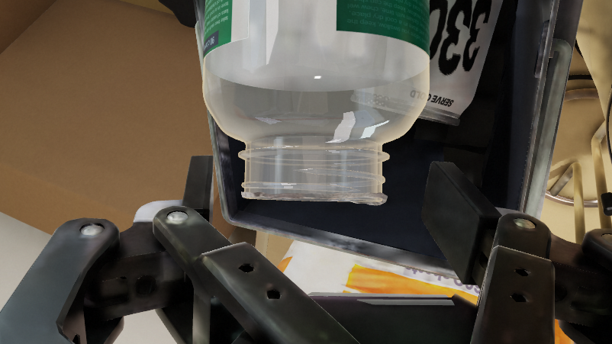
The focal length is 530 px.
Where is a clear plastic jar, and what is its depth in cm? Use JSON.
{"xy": [354, 81], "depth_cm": 15.4}
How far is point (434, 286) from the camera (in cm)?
53.2
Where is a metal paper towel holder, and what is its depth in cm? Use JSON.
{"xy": [579, 216], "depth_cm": 46.5}
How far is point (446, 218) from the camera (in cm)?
15.6
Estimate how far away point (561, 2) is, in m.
0.18
